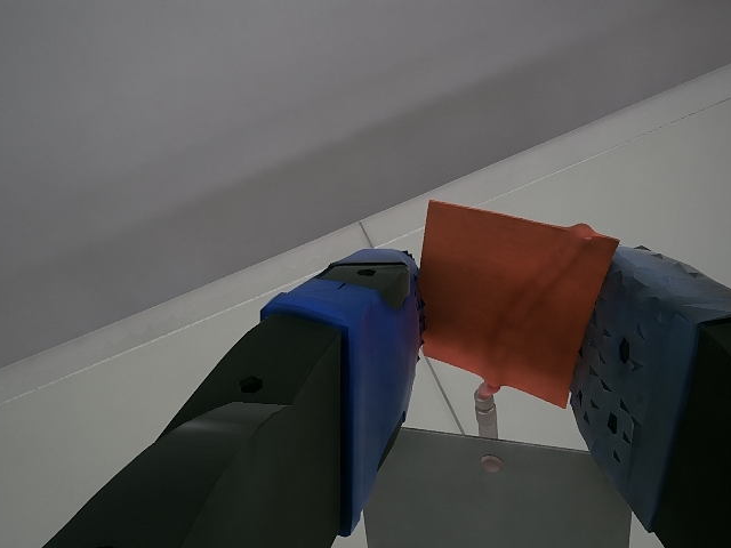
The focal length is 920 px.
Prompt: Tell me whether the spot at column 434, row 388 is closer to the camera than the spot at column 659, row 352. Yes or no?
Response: No

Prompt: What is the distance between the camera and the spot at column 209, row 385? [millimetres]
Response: Approximately 82 mm

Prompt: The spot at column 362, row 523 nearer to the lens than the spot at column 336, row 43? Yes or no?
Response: Yes

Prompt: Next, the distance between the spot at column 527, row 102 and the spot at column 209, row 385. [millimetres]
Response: Approximately 607 mm

